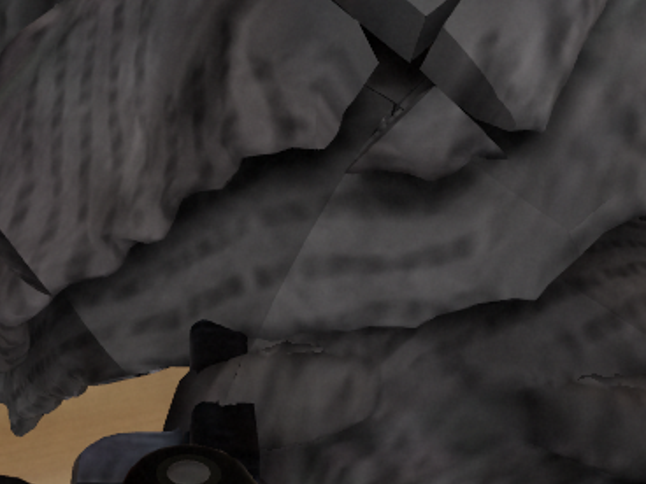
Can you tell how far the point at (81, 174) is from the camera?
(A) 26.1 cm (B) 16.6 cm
B

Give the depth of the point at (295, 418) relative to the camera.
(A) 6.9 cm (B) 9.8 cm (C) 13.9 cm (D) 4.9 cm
C

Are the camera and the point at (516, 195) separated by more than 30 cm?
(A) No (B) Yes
A

